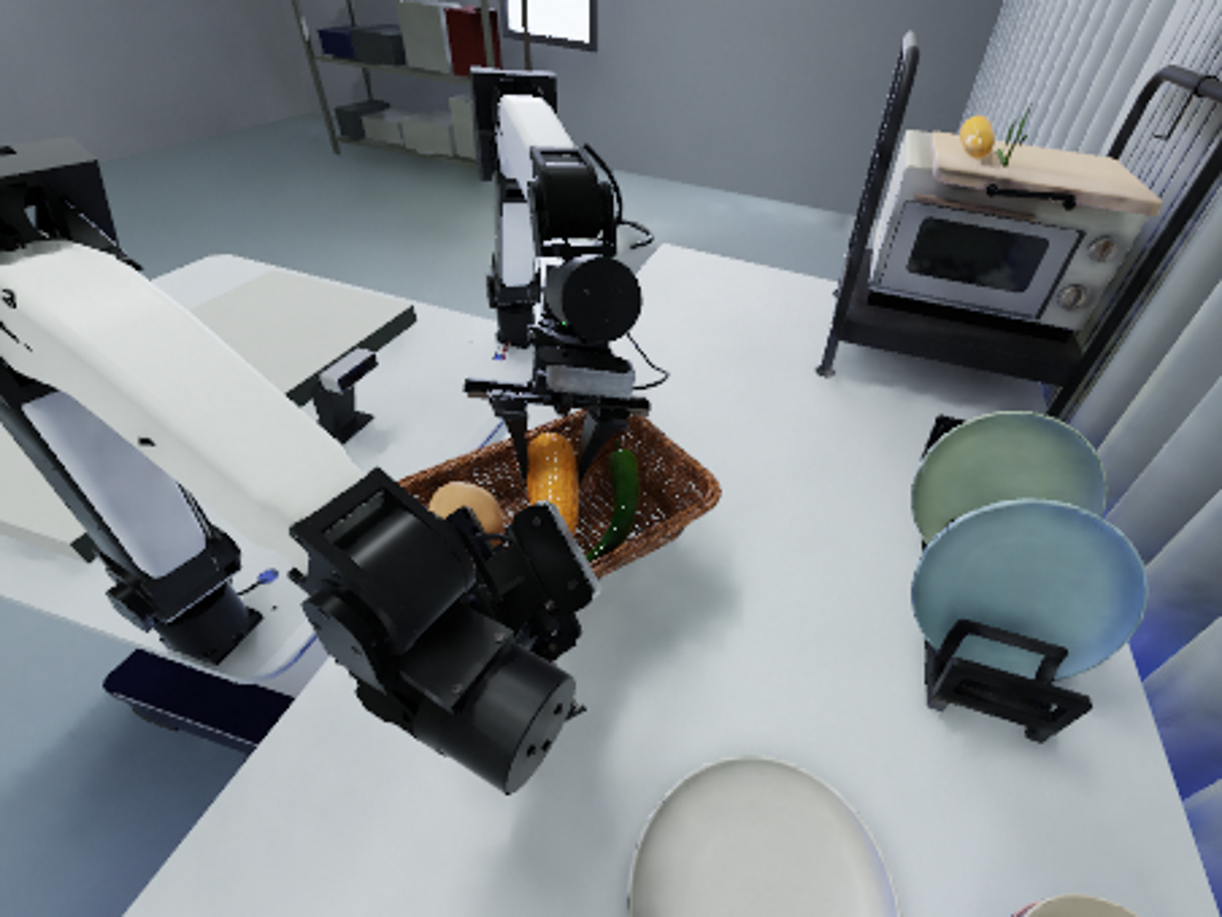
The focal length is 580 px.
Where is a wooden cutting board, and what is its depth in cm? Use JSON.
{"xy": [1050, 177], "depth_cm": 76.4}
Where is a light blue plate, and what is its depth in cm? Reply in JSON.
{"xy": [1015, 585], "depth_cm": 55.8}
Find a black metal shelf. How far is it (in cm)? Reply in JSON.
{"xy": [982, 342], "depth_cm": 89.7}
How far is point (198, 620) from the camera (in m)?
0.505
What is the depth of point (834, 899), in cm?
43.2
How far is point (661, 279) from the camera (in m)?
1.201
